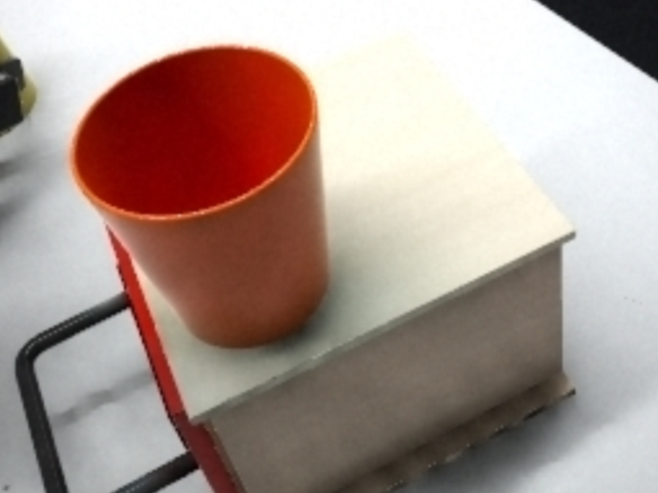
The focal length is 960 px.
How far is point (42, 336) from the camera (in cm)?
42.8
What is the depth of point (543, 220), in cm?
36.0
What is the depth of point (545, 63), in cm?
60.1
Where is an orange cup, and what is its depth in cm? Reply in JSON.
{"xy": [254, 205], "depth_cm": 27.4}
